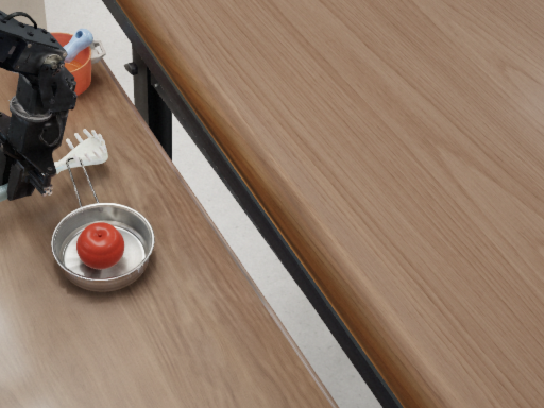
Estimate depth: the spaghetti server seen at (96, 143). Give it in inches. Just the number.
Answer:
35.9
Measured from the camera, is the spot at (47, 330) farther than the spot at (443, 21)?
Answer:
nope
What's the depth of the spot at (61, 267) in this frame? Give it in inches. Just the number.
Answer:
32.0
